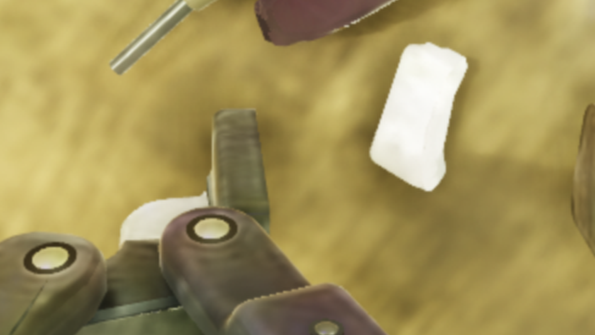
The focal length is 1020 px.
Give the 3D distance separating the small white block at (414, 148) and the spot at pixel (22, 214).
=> 68 mm
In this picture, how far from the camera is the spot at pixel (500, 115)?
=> 173 mm
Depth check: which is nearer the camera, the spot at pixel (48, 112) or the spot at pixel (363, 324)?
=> the spot at pixel (363, 324)
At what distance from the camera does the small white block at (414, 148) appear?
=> 167 mm
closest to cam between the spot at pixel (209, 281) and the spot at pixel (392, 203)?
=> the spot at pixel (209, 281)
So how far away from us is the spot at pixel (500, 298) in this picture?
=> 188 mm
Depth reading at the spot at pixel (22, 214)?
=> 175 mm
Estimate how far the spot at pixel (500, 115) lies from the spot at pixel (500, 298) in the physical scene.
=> 36 mm
